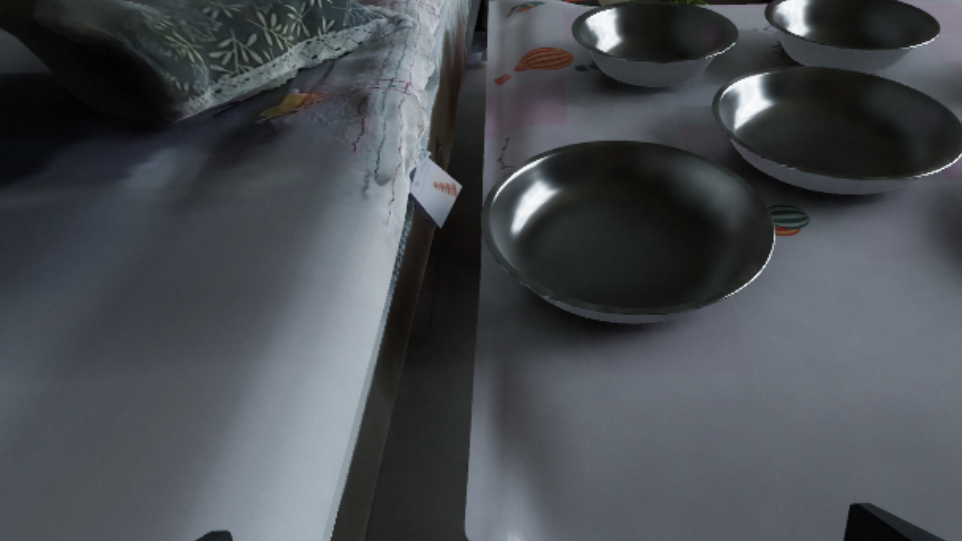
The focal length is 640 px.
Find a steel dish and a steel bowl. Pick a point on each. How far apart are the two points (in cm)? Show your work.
Steel dish: pixel (662, 247), depth ≈ 43.8 cm
Steel bowl: pixel (613, 29), depth ≈ 68.1 cm
Offset in the image plane ≈ 24.4 cm
Depth offset = 68.1 − 43.8 = 24.3 cm
Straight-line distance = √(offset in the image plane² + depth offset²) = √(24.4² + 24.3²) = 34.4 cm
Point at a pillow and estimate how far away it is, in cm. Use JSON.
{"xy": [182, 49], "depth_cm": 47.3}
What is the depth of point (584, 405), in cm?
34.6
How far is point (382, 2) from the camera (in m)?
0.669
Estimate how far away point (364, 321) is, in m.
0.333
